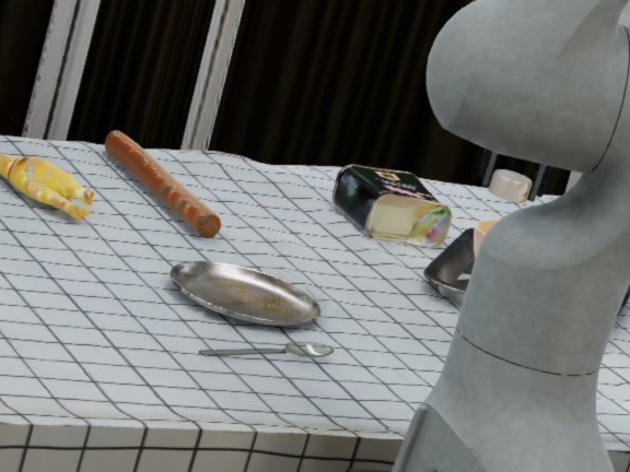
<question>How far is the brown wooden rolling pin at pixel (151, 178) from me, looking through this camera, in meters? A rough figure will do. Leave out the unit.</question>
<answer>2.5</answer>
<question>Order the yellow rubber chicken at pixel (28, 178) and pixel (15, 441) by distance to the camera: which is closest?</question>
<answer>pixel (15, 441)</answer>
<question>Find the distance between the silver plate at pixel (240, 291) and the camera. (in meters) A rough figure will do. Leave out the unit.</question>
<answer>2.3</answer>
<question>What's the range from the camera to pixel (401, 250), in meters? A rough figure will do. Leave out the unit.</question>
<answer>2.5</answer>
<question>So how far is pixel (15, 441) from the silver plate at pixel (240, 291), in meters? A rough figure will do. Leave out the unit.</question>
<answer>0.5</answer>
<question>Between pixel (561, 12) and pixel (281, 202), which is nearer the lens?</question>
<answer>pixel (561, 12)</answer>
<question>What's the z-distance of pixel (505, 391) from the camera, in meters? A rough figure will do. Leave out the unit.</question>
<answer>1.8</answer>
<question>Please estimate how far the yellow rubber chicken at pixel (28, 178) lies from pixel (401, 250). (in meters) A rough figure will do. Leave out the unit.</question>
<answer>0.4</answer>
